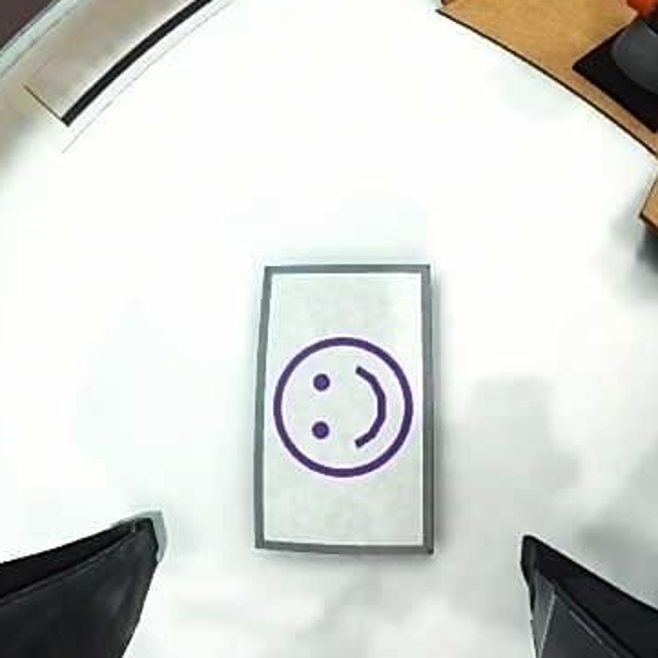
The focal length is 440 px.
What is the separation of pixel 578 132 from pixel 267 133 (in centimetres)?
14.3

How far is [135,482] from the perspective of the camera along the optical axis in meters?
0.157

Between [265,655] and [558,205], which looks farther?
[558,205]

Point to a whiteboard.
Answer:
(359, 352)

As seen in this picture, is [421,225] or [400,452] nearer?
[400,452]

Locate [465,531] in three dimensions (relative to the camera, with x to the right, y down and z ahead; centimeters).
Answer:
(4.5, 7.0, 13.7)

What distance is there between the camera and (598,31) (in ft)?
0.583

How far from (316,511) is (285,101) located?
0.175m

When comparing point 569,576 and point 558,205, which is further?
point 558,205

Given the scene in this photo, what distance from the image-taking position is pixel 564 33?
0.588 feet

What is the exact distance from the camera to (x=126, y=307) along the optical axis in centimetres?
17.5

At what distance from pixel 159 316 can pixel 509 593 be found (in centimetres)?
17.0

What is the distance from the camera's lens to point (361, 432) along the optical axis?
5.58 inches

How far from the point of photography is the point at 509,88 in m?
0.176

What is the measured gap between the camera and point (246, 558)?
14.5cm

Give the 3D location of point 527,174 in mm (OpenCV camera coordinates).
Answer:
(82, -66, 164)

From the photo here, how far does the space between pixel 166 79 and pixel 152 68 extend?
19 millimetres

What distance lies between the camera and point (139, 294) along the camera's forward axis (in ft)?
0.575
